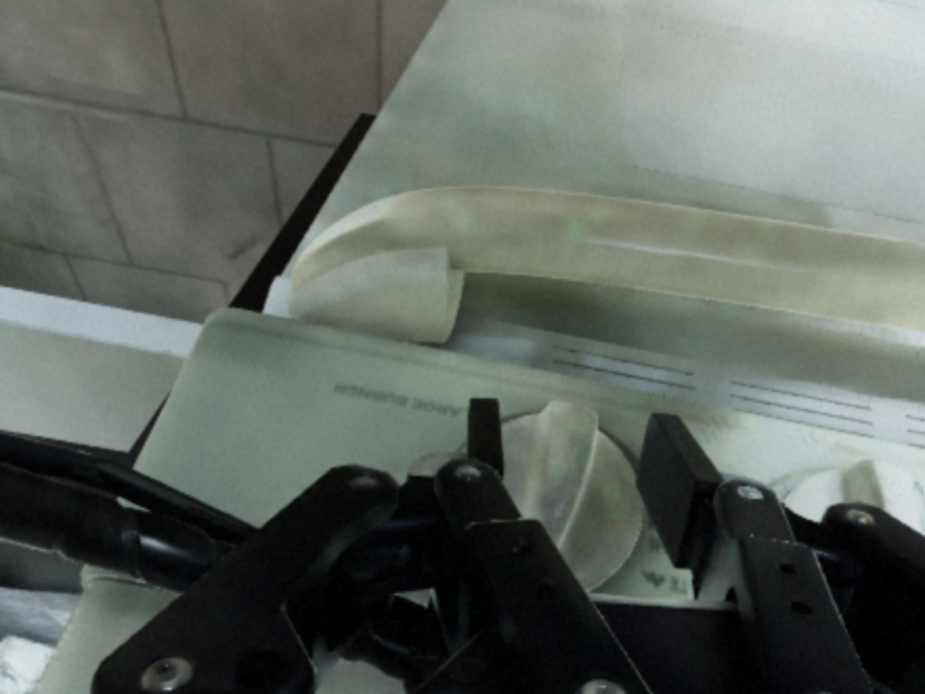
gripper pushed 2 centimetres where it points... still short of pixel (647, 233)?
Yes.
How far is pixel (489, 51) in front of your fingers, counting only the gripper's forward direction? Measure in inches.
11.8 inches.
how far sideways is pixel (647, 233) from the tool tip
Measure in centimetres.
Right: 2.8 centimetres.
